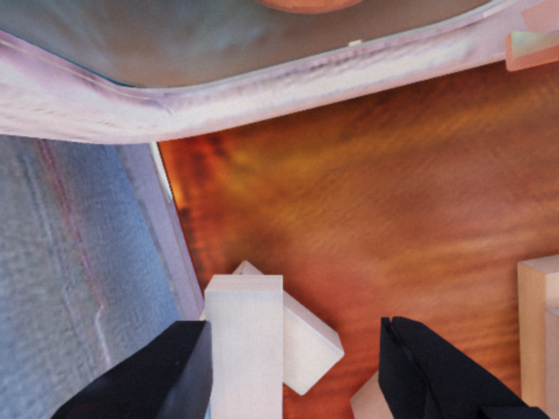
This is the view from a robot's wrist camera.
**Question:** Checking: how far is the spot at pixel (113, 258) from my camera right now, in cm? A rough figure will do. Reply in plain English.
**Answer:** Depth: 27 centimeters.

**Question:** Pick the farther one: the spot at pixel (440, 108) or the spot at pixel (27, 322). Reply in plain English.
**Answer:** The farther one is the spot at pixel (27, 322).

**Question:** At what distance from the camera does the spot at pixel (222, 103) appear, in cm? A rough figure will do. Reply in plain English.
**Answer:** Around 9 centimeters.

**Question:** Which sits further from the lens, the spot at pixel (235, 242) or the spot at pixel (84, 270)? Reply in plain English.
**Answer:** It would be the spot at pixel (84, 270).

